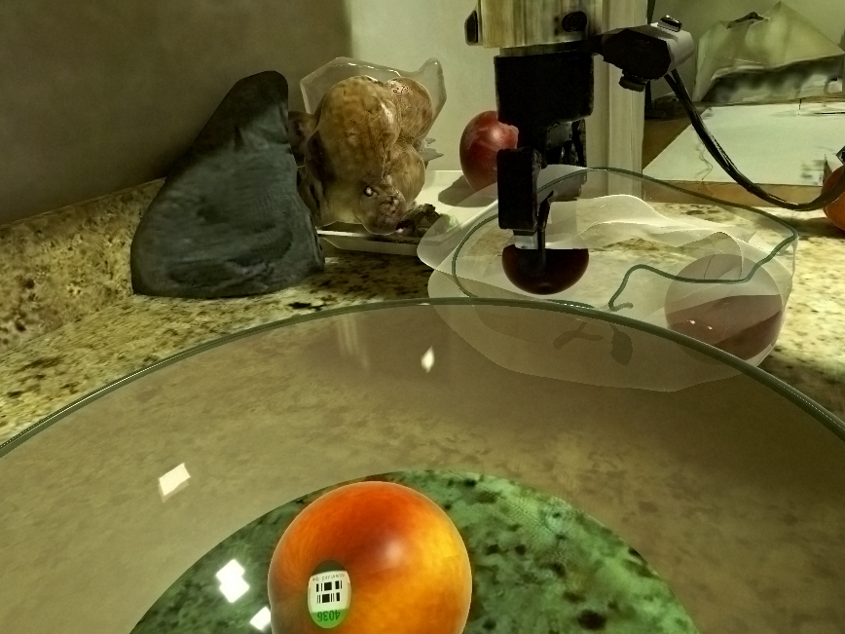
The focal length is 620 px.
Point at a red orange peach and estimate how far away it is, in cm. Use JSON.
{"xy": [383, 574], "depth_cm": 19.2}
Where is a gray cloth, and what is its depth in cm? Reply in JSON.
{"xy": [200, 213], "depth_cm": 64.2}
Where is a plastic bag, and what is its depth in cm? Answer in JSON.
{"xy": [364, 150], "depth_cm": 64.5}
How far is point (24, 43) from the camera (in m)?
0.546
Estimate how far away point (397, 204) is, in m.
0.665
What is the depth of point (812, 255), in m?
0.544
